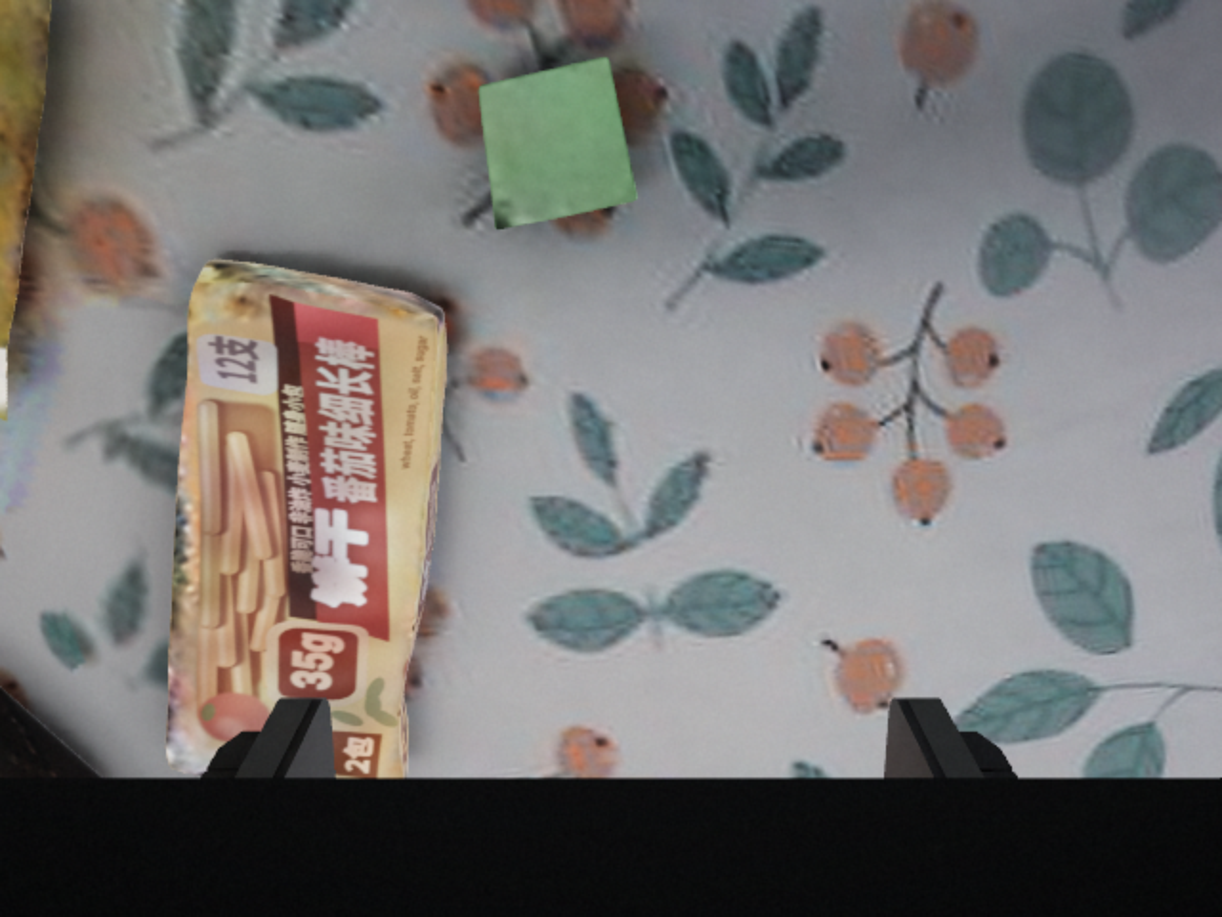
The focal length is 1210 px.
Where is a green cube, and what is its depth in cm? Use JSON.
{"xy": [573, 123], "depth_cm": 30.5}
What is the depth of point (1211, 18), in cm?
33.3
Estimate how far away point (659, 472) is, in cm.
37.1
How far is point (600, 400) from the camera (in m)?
0.364
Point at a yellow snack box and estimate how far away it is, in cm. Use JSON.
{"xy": [251, 621], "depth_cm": 35.8}
